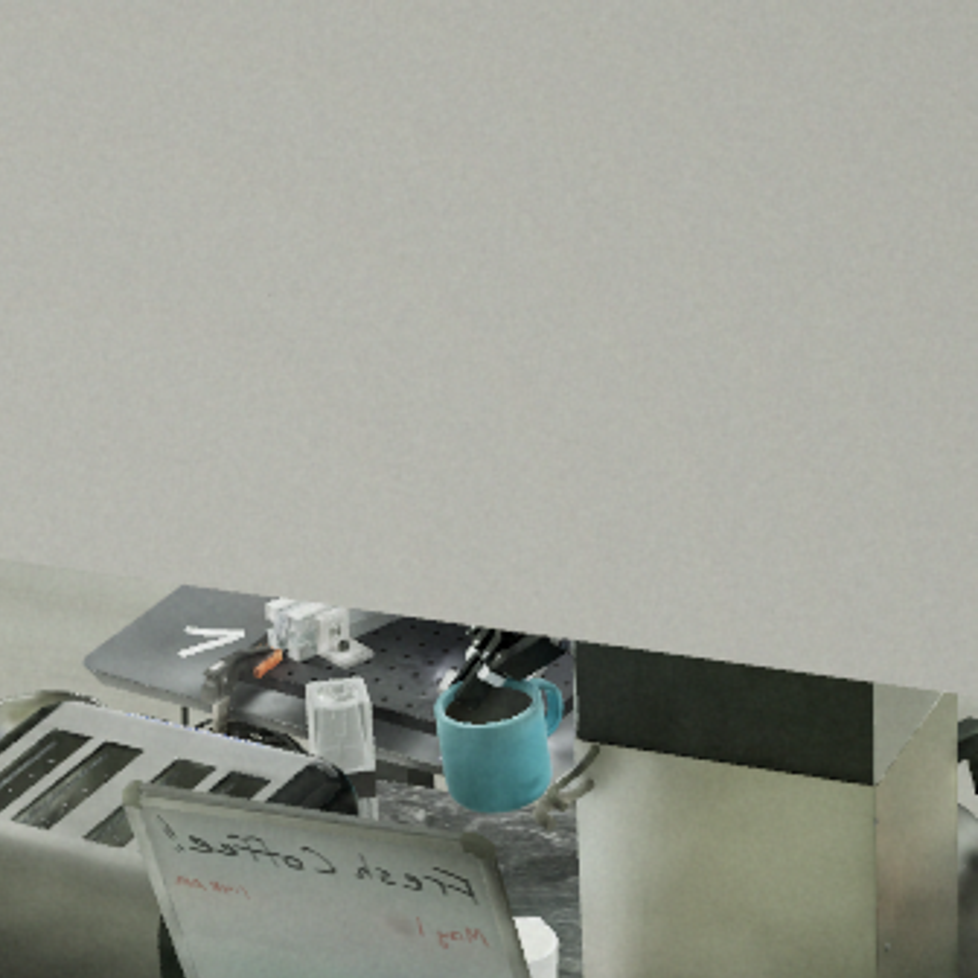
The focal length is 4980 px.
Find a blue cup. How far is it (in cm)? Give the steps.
Location: (475, 743)
Endpoints: (442, 752), (547, 739)
Apparent span = sqrt((547 - 442)**2 + (752 - 739)**2) = 106 px
Physical span ~ 8.3 cm
Distance = focal length * physical span / apparent span = 4980 * 8.3 / 106 = 389.9 cm
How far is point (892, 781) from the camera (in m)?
3.33
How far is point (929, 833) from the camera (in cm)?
343.3
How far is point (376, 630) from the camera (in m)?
4.54
